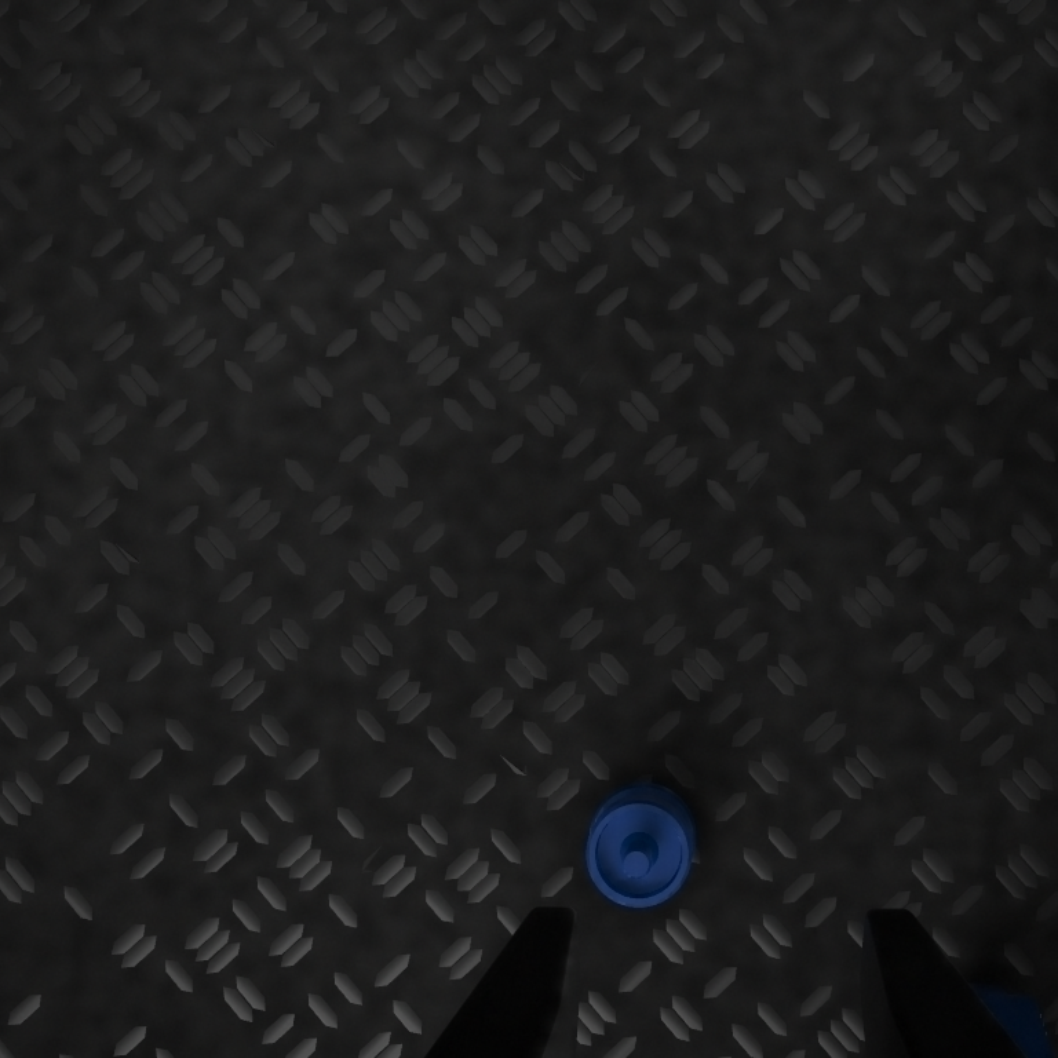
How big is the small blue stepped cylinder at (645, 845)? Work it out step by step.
Physical size ≈ 1.3 cm
Edges: (589, 834), (693, 855)
Size in pixels = sqrt((693 - 589)^2 + (855 - 834)^2) = 106 px
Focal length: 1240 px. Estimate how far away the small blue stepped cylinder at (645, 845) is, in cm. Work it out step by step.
Depth = focal length * physical size / size in pixels = 1240 * 1.3 / 106 = 15.2 cm
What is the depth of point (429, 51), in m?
0.182
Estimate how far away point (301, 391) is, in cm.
17.8
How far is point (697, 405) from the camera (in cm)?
17.8
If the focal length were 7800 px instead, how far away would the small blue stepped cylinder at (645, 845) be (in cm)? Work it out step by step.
Depth = focal length * physical size / size in pixels = 7800 * 1.3 / 106 = 95.7 cm
